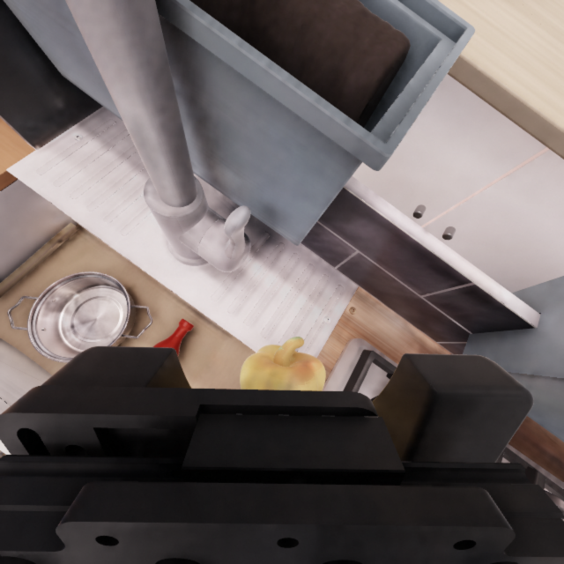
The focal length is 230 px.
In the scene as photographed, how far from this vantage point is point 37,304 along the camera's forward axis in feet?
0.807

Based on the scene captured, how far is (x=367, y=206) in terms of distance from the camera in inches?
5.92

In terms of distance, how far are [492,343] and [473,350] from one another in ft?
0.047

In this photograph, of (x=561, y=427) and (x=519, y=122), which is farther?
(x=519, y=122)

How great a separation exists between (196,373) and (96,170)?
235mm

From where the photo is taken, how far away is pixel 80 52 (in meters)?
0.135

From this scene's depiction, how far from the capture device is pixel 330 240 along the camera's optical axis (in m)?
0.204

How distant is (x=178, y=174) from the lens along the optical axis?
0.122 metres

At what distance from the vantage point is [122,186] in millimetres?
219

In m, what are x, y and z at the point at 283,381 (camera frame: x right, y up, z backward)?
(0.001, -0.050, -0.116)

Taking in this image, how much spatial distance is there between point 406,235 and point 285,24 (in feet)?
0.412

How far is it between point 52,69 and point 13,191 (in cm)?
11.4

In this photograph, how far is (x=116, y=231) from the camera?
0.681ft

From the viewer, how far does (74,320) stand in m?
0.270

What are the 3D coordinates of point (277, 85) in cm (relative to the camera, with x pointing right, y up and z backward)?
(-0.2, 6.5, -7.6)

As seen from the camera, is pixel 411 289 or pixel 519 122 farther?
pixel 519 122

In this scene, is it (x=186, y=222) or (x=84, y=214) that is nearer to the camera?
(x=186, y=222)
